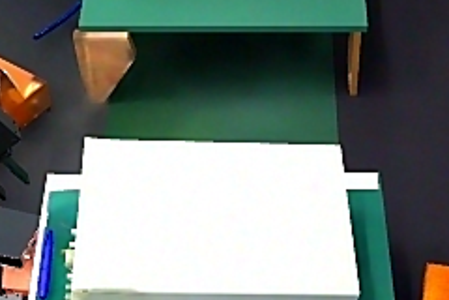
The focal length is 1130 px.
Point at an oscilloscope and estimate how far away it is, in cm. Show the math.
Pixel: (268, 250)
Edge pixels: (69, 243), (353, 245)
Apparent span = sqrt((353 - 69)**2 + (245 - 243)**2) = 284 px
Real span ~ 41.1 cm
Distance from the camera = focal length * real span / apparent span = 1130 * 41.1 / 284 = 163.5 cm
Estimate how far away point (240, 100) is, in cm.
234.5
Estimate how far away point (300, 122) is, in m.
2.302
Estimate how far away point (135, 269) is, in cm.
159.7
